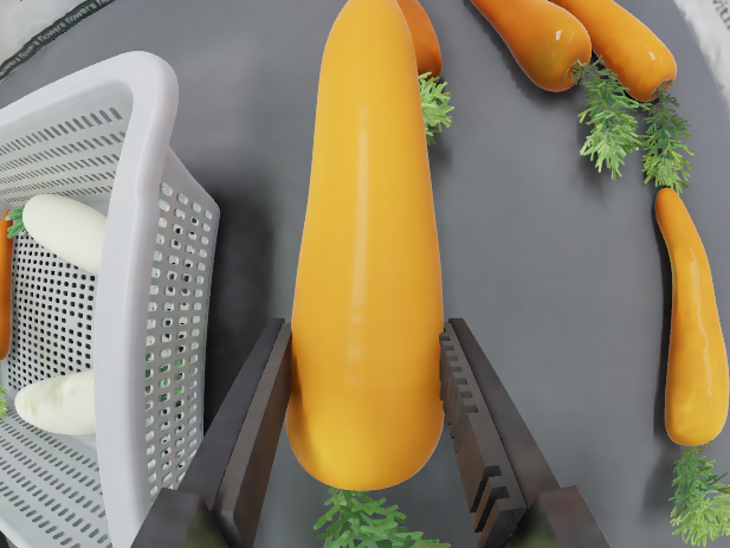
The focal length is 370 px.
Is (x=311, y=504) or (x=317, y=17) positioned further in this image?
(x=317, y=17)

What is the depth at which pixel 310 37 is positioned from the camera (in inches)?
8.56

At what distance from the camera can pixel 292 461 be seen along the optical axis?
7.58 inches

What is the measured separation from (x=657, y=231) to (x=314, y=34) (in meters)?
0.25

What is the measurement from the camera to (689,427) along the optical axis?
0.13 meters

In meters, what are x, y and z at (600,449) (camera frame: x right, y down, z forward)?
(0.133, 0.098, 0.165)

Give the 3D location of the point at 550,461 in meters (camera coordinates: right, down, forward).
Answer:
(0.102, 0.102, 0.170)

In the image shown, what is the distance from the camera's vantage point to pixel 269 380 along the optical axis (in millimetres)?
66

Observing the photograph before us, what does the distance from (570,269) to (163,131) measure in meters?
0.20

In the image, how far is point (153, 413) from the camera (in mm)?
140

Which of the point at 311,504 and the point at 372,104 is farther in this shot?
the point at 311,504

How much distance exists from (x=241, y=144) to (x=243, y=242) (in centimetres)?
6.3

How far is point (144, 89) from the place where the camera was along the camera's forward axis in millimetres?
105

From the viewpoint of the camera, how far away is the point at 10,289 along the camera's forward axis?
0.774 ft

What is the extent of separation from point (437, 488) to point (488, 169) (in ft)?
0.58

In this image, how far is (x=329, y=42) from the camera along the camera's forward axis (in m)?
0.09

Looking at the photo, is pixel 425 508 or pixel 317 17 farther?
pixel 317 17
